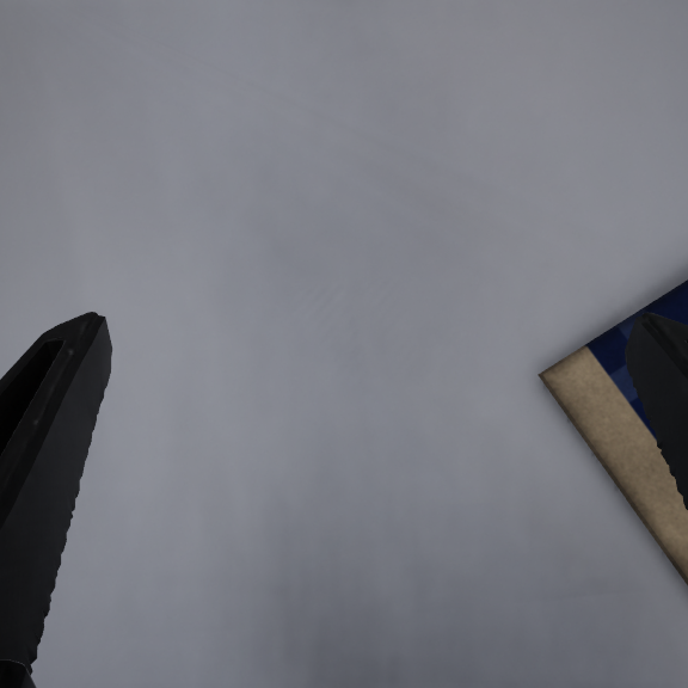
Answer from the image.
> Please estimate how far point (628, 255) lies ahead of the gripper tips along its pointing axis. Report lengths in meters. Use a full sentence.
Ignoring sideways offset, point (628, 255) is ahead of the fingertips along the gripper's pointing direction by 0.182 m.
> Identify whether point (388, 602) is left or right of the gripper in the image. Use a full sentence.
For alignment with point (388, 602), the direction of travel is right.
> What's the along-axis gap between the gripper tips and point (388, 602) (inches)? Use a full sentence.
Looking down the gripper's axis, the fingertips are behind point (388, 602) by 2.3 in.
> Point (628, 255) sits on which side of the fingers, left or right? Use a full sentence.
To bring the tool in line with point (628, 255), nudge it right.
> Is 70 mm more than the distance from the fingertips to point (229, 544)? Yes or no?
no
